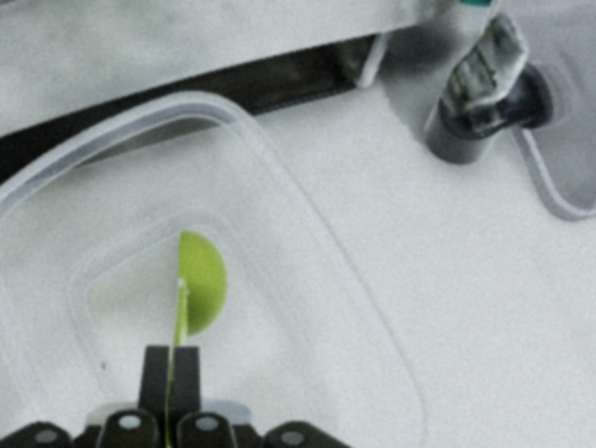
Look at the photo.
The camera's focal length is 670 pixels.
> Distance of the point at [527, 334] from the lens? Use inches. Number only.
11.0
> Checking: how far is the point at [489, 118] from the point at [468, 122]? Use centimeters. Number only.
1.3
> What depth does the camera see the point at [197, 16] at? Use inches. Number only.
8.0
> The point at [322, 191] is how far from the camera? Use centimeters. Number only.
29.4
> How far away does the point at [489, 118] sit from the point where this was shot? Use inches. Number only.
10.3
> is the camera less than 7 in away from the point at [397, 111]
no
